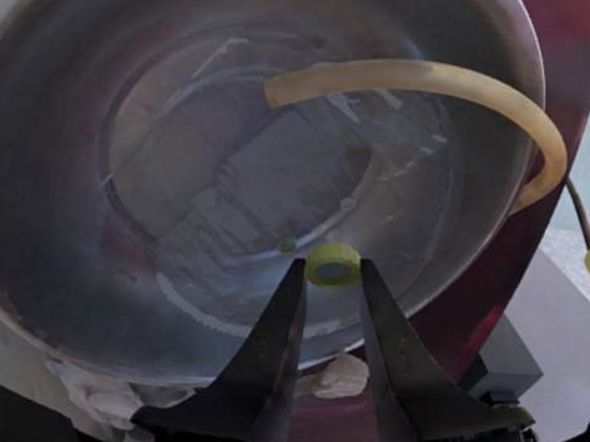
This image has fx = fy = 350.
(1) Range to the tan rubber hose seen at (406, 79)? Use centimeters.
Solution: Somewhere near 15.1 centimeters.
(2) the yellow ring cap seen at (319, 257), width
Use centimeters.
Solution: Just about 1.9 centimeters.
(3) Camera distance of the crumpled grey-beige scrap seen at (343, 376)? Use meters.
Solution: It's roughly 0.301 meters from the lens.
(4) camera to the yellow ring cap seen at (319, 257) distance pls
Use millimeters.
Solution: It's about 117 millimeters away.
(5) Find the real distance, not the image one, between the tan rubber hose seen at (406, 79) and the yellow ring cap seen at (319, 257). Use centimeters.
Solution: Straight line: 9.1 centimeters.
